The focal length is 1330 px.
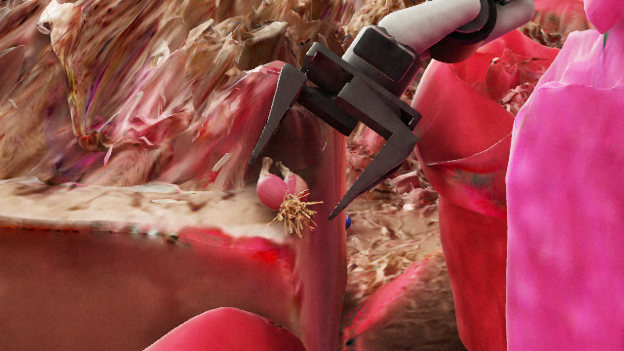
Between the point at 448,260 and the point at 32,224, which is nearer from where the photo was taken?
the point at 32,224

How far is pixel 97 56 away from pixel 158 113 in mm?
70

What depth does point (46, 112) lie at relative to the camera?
3.532ft

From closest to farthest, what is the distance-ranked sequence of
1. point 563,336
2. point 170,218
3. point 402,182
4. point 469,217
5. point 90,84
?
point 563,336, point 170,218, point 90,84, point 469,217, point 402,182

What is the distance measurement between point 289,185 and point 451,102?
257mm

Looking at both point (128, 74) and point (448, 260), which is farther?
point (448, 260)

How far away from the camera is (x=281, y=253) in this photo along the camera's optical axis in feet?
3.25

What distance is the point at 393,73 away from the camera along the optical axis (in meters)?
0.96

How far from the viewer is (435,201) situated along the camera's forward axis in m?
1.70

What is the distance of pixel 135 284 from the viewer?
3.318 ft

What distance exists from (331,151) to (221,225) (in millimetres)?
204

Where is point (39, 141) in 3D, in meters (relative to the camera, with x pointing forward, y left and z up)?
(1.069, 0.219, 0.027)

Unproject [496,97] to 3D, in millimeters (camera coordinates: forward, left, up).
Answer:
(1332, -185, 78)

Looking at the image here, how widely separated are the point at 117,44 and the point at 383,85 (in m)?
0.22

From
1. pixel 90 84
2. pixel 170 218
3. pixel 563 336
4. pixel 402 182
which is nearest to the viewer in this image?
pixel 563 336

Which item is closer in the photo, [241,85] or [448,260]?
[241,85]

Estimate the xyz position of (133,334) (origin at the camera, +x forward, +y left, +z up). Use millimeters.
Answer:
(1028, 138, -123)

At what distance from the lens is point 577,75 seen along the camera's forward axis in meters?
0.84

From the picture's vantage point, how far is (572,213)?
0.84 meters

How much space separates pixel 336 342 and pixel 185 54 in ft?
1.30

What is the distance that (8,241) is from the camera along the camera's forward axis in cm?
100.7

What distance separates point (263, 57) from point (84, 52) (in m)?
0.15

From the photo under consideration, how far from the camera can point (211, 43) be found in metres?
1.08
